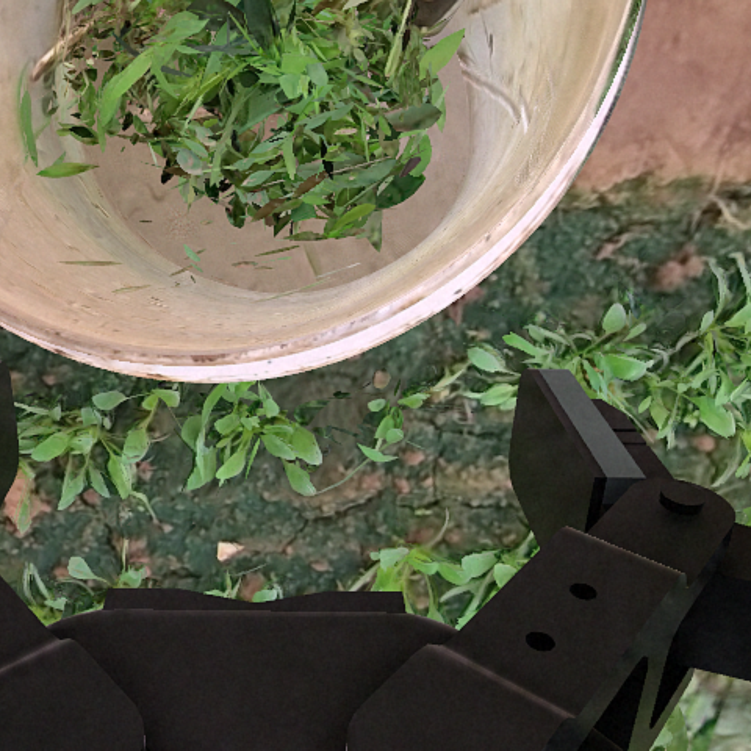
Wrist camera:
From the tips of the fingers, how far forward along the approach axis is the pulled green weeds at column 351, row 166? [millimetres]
317 millimetres
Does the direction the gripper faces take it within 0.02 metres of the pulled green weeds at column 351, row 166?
No
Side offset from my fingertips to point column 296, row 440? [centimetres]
Right by 1.4 centimetres
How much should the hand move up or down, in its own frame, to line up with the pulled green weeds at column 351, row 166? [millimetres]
Down by 24 millimetres
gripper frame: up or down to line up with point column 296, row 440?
Down
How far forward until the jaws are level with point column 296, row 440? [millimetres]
384 millimetres
